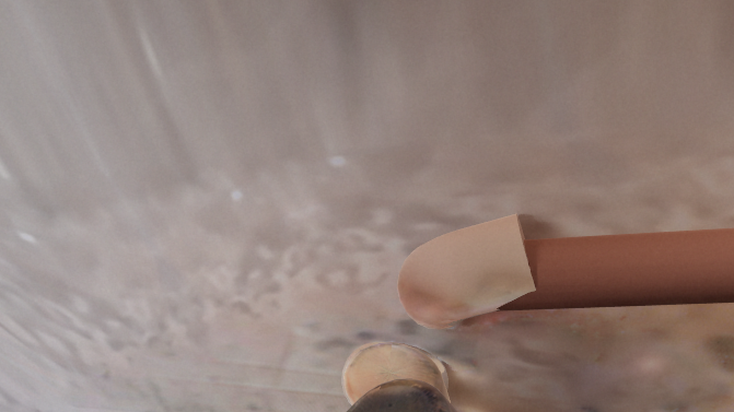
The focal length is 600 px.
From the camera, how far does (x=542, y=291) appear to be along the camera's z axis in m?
0.195

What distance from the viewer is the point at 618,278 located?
18.9 centimetres

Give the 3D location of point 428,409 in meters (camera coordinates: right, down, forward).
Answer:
(0.013, 0.042, 0.119)

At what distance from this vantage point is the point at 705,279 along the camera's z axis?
182 mm

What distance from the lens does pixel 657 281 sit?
7.32 inches

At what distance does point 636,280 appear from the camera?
0.615 ft

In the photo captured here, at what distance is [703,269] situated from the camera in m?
0.182

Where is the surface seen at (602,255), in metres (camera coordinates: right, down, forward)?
(0.078, 0.016, 0.192)

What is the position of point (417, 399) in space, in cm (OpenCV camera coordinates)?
(1.1, 4.0, 12.2)

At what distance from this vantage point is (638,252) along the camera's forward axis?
18.9 cm

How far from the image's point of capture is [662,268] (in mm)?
185

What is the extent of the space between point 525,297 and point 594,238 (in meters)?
0.031

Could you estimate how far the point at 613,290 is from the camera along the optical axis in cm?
19.0

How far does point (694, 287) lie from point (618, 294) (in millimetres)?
23
